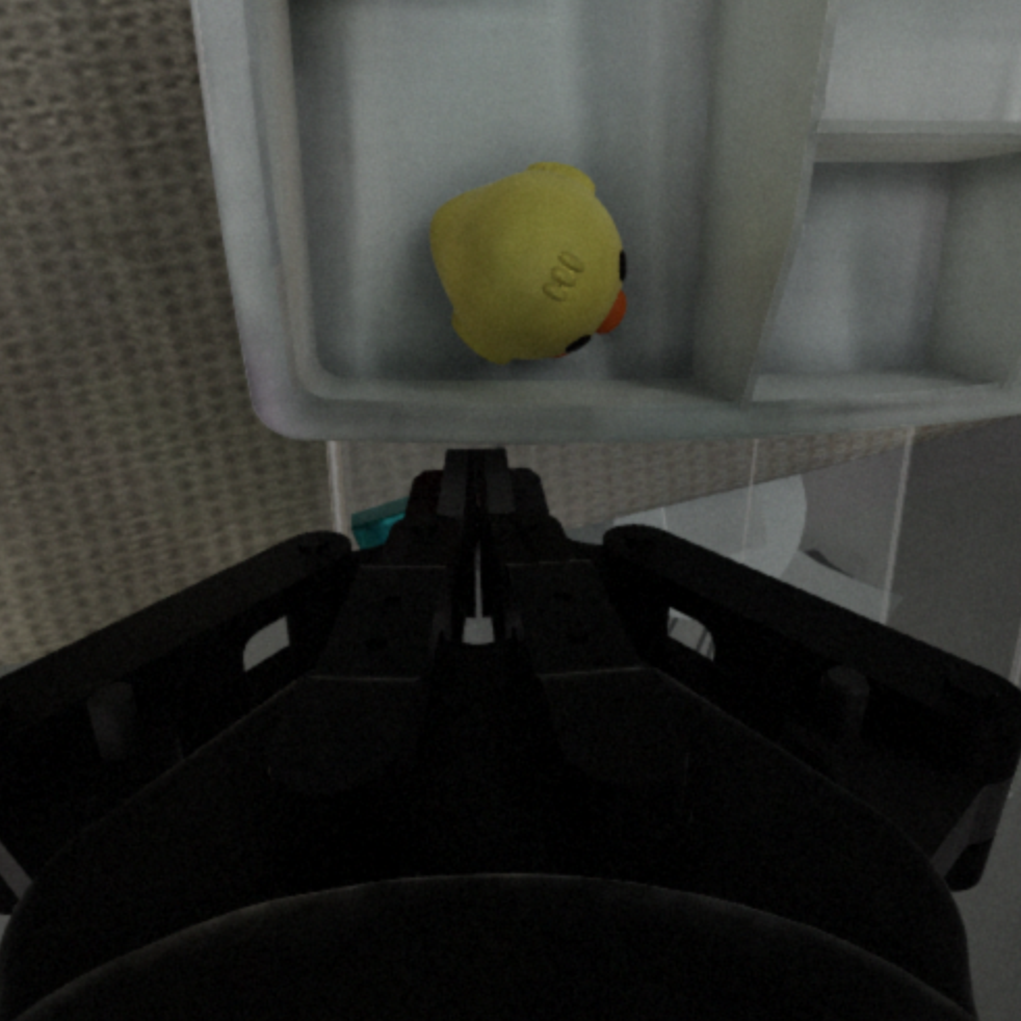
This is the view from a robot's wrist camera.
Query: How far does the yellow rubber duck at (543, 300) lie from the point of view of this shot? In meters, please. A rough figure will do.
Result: 0.11 m
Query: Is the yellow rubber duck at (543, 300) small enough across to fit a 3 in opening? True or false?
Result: True
